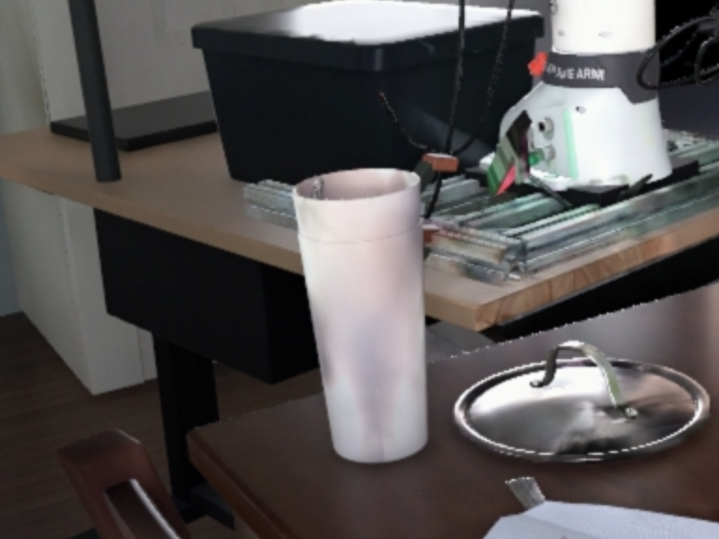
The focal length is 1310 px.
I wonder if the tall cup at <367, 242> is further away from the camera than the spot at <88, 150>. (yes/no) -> no
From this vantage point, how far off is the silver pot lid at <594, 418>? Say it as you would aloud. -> three feet
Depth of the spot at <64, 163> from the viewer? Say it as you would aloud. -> six feet
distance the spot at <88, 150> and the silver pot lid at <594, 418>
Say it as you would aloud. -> four feet
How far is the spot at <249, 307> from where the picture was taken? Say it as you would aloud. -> six feet
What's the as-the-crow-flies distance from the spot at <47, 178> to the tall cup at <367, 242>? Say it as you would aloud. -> three feet
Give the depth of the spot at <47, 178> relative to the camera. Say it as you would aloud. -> six feet
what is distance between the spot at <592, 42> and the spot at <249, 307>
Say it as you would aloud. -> two feet
